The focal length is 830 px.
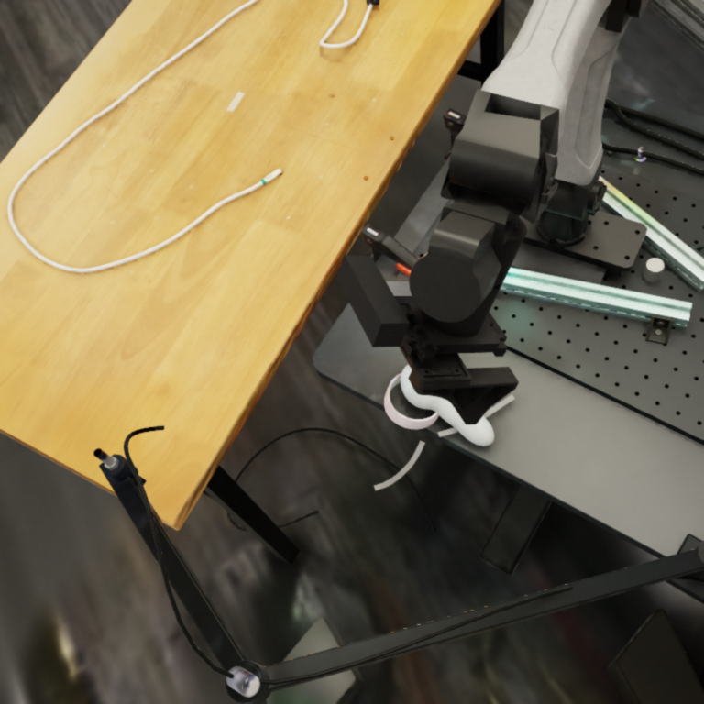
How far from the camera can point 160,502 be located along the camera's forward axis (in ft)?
3.424

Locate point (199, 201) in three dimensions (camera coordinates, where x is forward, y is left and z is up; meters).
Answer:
(1.245, 0.229, 0.226)

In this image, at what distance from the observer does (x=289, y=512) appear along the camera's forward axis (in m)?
1.777

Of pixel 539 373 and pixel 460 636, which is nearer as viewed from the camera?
pixel 460 636

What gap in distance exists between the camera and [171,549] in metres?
0.767

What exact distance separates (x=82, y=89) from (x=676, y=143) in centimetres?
94.3

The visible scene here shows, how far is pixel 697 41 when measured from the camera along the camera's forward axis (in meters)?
2.149

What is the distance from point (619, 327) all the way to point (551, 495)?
0.232 m

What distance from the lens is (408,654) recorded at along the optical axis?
1.615m

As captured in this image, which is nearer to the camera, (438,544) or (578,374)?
(578,374)

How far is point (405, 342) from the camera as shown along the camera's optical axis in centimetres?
71.4

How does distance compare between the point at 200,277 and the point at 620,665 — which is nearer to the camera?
the point at 200,277

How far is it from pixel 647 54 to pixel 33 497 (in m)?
1.885

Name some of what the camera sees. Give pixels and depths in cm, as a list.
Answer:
- white rope [123,261]: 121.0 cm
- hand controller [437,403]: 100.5 cm

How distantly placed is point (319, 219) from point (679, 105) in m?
1.312

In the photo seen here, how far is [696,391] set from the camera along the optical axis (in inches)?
38.84

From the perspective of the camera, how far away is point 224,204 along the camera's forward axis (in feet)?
4.049

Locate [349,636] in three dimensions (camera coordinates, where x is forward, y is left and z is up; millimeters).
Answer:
(1647, 5, -566)
